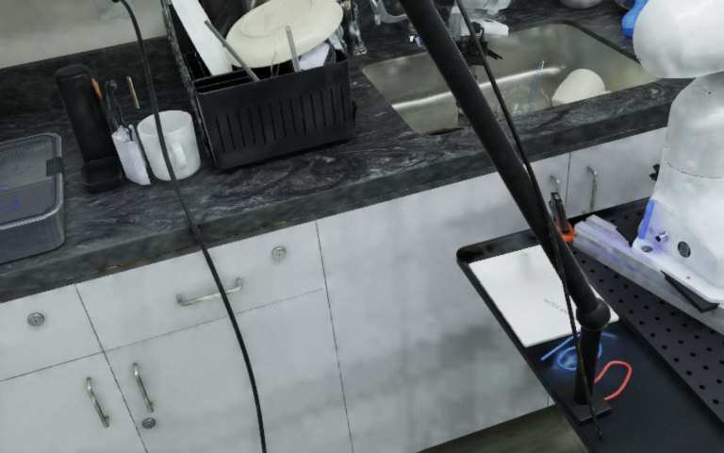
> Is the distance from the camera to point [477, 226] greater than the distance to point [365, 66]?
no
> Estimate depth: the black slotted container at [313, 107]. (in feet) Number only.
4.0
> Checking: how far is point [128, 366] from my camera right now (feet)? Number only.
4.1
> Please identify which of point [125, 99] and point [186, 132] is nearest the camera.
point [186, 132]
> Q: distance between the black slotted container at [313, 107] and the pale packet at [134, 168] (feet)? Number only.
1.1
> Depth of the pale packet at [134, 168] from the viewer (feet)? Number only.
4.0
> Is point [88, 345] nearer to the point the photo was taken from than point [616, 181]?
yes
